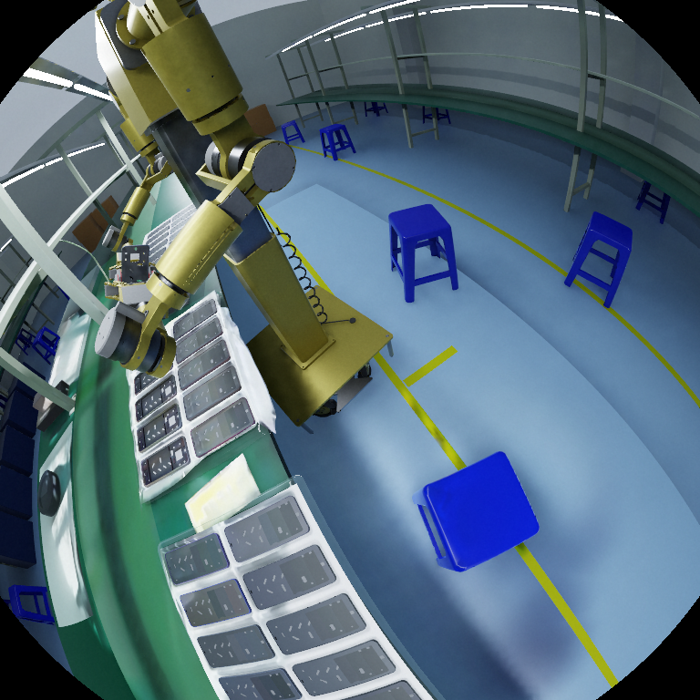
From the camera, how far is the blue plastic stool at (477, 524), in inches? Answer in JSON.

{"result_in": 23.8}

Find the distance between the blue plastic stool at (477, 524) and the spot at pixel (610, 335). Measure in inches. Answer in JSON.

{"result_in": 51.1}

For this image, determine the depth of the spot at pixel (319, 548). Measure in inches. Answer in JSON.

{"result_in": 15.9}

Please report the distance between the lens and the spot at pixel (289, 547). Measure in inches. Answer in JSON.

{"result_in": 16.2}

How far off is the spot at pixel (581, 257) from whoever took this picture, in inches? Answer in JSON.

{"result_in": 46.8}

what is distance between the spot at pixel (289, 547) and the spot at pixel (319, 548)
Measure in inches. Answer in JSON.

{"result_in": 2.1}

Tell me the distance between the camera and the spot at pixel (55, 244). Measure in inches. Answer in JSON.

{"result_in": 22.4}

